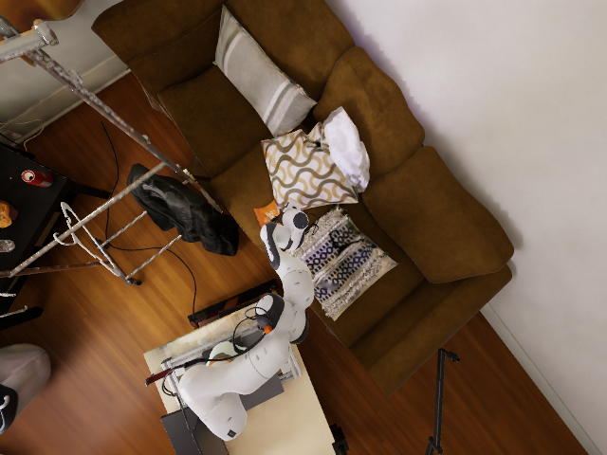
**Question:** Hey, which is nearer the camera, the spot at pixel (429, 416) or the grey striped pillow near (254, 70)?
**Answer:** Of the grey striped pillow near (254, 70) and the spot at pixel (429, 416), the one nearer the lens is the grey striped pillow near (254, 70).

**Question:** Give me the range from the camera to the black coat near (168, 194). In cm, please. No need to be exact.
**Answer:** Relative to the camera, the black coat near (168, 194) sits at a depth of 125 centimeters.

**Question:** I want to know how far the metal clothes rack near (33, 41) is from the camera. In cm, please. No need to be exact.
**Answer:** The metal clothes rack near (33, 41) has a depth from the camera of 42 centimeters.

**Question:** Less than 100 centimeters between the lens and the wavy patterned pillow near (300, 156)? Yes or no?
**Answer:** No.

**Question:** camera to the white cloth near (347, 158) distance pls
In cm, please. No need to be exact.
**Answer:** The estimated depth of the white cloth near (347, 158) from the camera is 136 centimeters.

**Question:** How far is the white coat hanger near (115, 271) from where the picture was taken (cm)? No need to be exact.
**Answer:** Relative to the camera, the white coat hanger near (115, 271) sits at a depth of 129 centimeters.

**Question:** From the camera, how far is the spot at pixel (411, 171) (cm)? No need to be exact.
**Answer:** Seen from the camera, the spot at pixel (411, 171) lies at a depth of 131 centimeters.

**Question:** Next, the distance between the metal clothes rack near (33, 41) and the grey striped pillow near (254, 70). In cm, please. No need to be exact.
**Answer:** In the real scene, the metal clothes rack near (33, 41) and the grey striped pillow near (254, 70) are separated by 113 centimeters, point to point.

